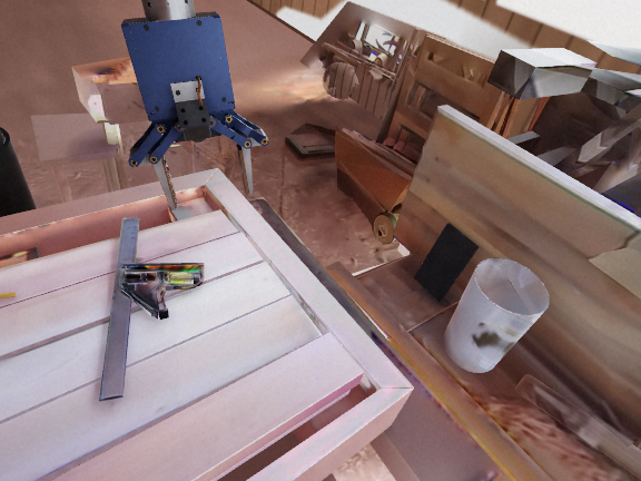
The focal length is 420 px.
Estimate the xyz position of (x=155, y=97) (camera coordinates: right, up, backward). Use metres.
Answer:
(-0.150, 0.130, -0.378)

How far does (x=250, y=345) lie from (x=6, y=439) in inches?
10.13

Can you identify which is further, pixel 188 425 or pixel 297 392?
pixel 297 392

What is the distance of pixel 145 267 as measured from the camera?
1.893 ft

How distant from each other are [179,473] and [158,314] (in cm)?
20.3

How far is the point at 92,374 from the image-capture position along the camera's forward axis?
46.7 centimetres

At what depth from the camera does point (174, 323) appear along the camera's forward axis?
21.05 inches

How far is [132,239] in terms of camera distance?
614 mm

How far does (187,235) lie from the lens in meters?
0.66

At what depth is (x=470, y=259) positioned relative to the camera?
83.9cm

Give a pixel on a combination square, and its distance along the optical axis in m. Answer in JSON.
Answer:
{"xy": [153, 274], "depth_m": 0.566}

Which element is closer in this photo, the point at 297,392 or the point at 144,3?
the point at 144,3

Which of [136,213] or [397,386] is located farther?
[136,213]

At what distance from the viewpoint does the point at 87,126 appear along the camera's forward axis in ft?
6.02

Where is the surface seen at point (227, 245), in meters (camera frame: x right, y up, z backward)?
(-0.146, -0.008, -0.654)

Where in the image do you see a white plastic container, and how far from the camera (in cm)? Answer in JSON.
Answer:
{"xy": [493, 314], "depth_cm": 67.7}

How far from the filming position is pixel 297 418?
0.45m

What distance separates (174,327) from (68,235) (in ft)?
0.93

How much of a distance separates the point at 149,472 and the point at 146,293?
0.23 metres
